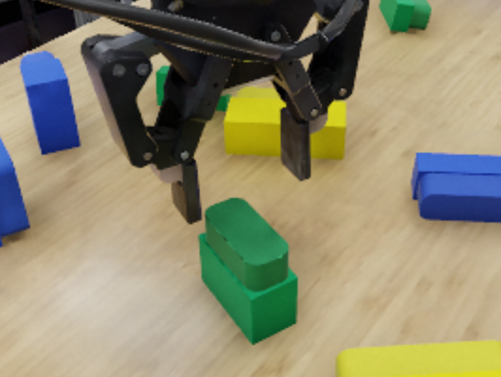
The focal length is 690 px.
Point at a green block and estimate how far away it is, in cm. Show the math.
Pixel: (232, 238)
Endpoints: (205, 211), (292, 324)
Span in the image = sqrt((292 - 205)^2 + (324 - 211)^2) = 143 px
True span ≈ 8.4 cm
Distance from the camera = focal length * true span / span in the image = 690 * 8.4 / 143 = 40.5 cm
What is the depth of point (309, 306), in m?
0.427
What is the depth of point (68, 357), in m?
0.396
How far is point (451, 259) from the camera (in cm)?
46.2
